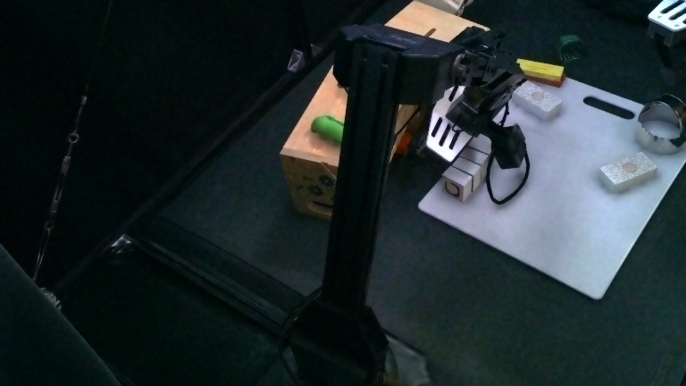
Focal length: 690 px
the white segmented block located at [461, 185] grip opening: 4.8 centimetres
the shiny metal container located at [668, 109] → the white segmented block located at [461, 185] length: 34.4 centimetres
